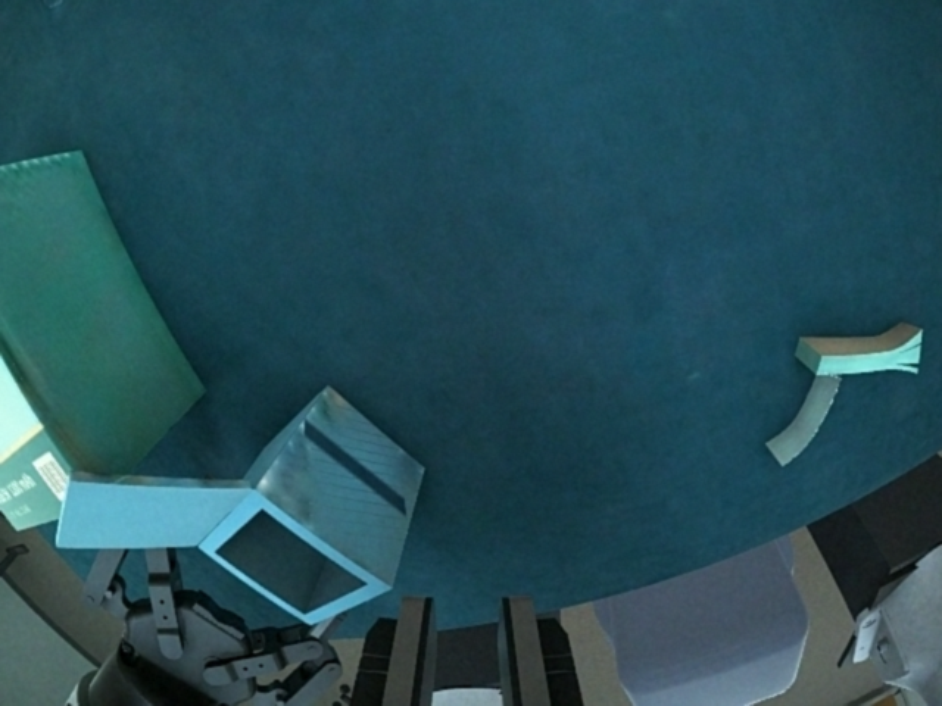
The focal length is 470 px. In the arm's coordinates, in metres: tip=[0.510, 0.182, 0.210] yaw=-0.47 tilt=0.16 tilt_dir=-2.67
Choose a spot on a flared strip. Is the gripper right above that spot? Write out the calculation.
Flared strip: at (823, 350)
Going straight down, the gripper lands at: (497, 362)
Offset right in the image ≈ 0.157 m
Offset up in the image ≈ 0.022 m
Image right, in the arm's axes = (cos(yaw), sin(yaw)) = (cos(-0.47), sin(-0.47)) = (0.892, -0.453)
Image up, in the arm's axes = (-sin(yaw), cos(yaw)) = (0.453, 0.892)
Move = offset right × image right + offset up × image up = 0.157 × (0.892, -0.453) + 0.022 × (0.453, 0.892) = (0.150, -0.051) m
Target = tip + move = (0.510, 0.182) + (0.150, -0.051) = (0.660, 0.131) m
Distance to move = √(0.150² + (-0.051)²) = 0.158 m
Lined up (within 0.02 m)? 0.158 ≥ 0.02, so no
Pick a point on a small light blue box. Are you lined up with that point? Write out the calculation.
Small light blue box: at (324, 494)
Going straight down, the gripper lands at: (497, 362)
Offset right in the image ≈ -0.067 m
Offset up in the image ≈ -0.035 m
Image right, in the arm's axes = (cos(yaw), sin(yaw)) = (cos(-0.47), sin(-0.47)) = (0.892, -0.453)
Image up, in the arm's axes = (-sin(yaw), cos(yaw)) = (0.453, 0.892)
Move = offset right × image right + offset up × image up = -0.067 × (0.892, -0.453) + (-0.035) × (0.453, 0.892) = (-0.076, -0.001) m
Target = tip + move = (0.510, 0.182) + (-0.076, -0.001) = (0.434, 0.181) m
Distance to move = √((-0.076)² + (-0.001)²) = 0.076 m
Lined up (within 0.02 m)? 0.076 ≥ 0.02, so no
